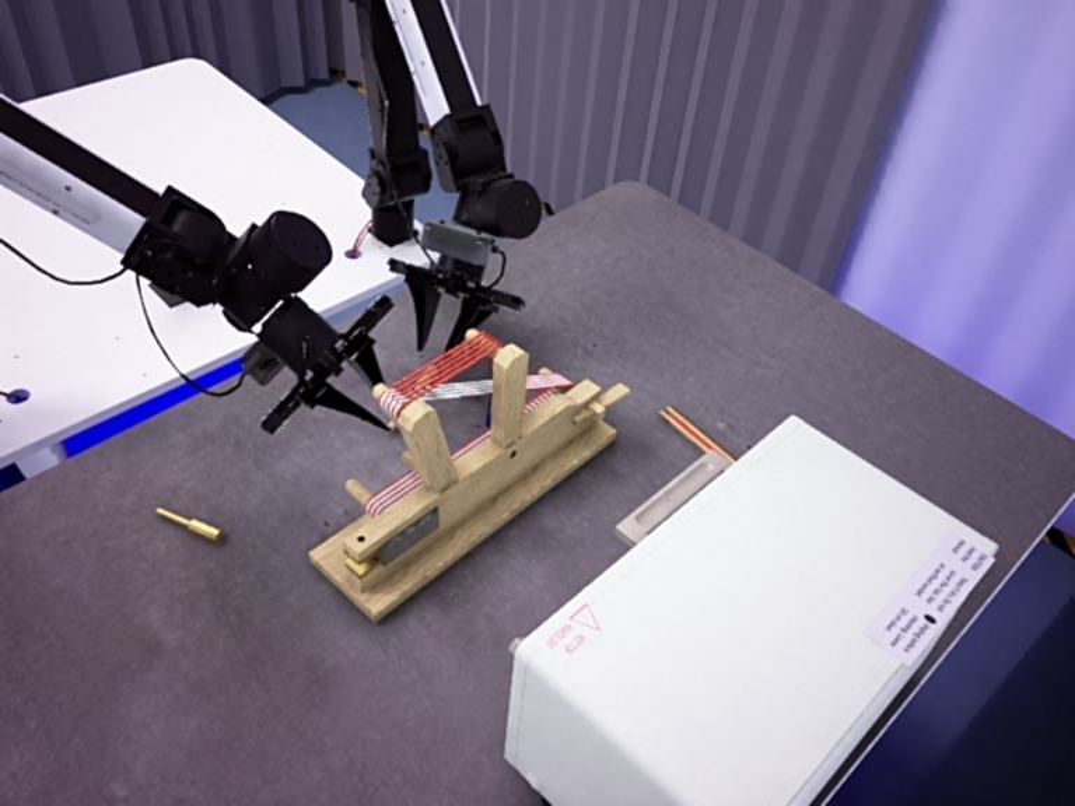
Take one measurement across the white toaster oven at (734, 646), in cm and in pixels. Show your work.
Physical size ≈ 21.6 cm
Endpoints: (622, 557), (857, 743)
Size in pixels = √((857 − 622)² + (743 − 557)²) = 300 px
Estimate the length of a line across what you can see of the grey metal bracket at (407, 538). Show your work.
Physical size ≈ 7.2 cm
Endpoints: (379, 559), (439, 516)
Size in pixels = √((439 − 379)² + (559 − 516)²) = 74 px
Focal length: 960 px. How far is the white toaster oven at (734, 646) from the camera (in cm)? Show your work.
Distance from the camera = focal length × physical size ÷ size in pixels = 960 × 21.6 ÷ 300 = 69.1 cm
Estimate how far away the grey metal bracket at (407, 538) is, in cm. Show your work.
Distance from the camera = focal length × physical size ÷ size in pixels = 960 × 7.2 ÷ 74 = 93.4 cm
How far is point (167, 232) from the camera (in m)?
0.813
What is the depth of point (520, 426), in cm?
97.7
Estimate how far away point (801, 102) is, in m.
2.022
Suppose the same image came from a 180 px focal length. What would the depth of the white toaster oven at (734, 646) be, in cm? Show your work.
Distance from the camera = focal length × physical size ÷ size in pixels = 180 × 21.6 ÷ 300 = 13.0 cm
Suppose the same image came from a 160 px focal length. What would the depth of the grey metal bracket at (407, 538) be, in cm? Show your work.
Distance from the camera = focal length × physical size ÷ size in pixels = 160 × 7.2 ÷ 74 = 15.6 cm
